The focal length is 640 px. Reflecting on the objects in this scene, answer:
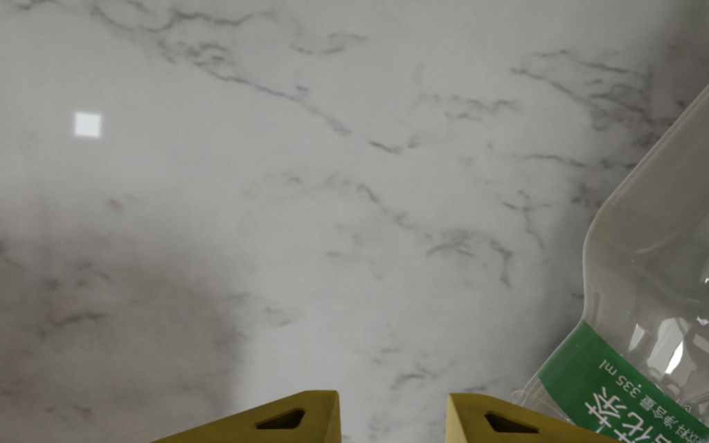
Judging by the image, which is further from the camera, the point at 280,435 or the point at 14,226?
the point at 14,226

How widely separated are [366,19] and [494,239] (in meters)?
0.070

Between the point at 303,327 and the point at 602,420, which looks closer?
the point at 602,420

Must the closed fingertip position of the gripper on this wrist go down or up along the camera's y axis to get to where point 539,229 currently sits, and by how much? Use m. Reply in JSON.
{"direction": "up", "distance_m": 0.025}

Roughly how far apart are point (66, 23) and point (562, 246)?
14.9cm

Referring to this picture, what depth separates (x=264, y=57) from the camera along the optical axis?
0.174m

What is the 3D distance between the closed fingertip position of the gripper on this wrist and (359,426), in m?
0.103

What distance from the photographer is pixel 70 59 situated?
174mm

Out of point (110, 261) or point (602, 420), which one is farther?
point (110, 261)

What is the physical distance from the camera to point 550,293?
0.609 ft

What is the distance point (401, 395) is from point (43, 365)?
0.107m

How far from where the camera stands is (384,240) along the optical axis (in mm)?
183

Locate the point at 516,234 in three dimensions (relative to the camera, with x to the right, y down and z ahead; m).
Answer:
(0.046, 0.004, 0.183)

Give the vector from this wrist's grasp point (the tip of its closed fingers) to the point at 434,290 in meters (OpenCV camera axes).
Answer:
(0.017, -0.008, 0.089)

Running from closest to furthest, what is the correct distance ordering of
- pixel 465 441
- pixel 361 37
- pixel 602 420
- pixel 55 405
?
pixel 465 441
pixel 602 420
pixel 361 37
pixel 55 405

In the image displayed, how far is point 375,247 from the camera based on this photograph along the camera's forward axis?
0.602ft

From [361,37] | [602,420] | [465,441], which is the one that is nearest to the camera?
[465,441]

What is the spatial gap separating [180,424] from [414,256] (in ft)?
0.285

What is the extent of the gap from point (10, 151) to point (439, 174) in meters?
0.119

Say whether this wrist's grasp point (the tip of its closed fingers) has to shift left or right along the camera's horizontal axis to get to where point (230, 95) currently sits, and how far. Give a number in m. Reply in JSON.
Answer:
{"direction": "left", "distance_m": 0.040}

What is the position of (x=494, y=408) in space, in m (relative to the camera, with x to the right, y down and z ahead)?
(0.017, 0.023, 0.080)

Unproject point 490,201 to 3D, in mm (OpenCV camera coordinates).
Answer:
(38, -6, 181)

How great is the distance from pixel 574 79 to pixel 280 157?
0.271ft

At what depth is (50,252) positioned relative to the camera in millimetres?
184

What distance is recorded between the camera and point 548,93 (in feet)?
0.575

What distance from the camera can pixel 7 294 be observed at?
187 mm

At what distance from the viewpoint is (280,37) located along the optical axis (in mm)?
173
